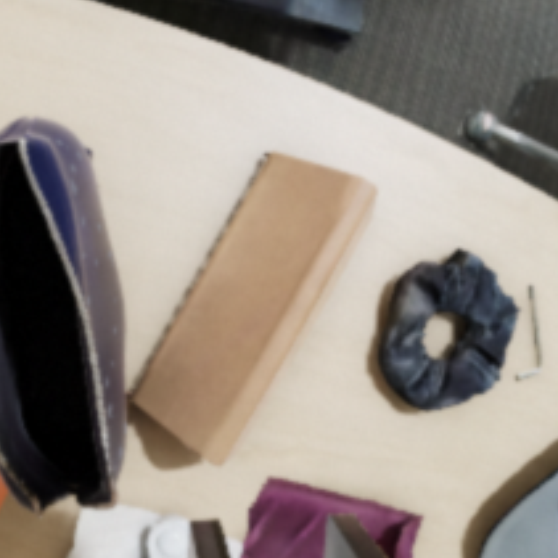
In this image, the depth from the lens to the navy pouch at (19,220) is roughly 13.4 inches.
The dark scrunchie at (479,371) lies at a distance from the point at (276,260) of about 5.9 inches.
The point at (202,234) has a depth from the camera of 14.8 inches.
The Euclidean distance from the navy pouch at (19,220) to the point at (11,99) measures 2.9 inches.
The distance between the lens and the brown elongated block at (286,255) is 13.2 inches.
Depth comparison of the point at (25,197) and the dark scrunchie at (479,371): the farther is the dark scrunchie at (479,371).
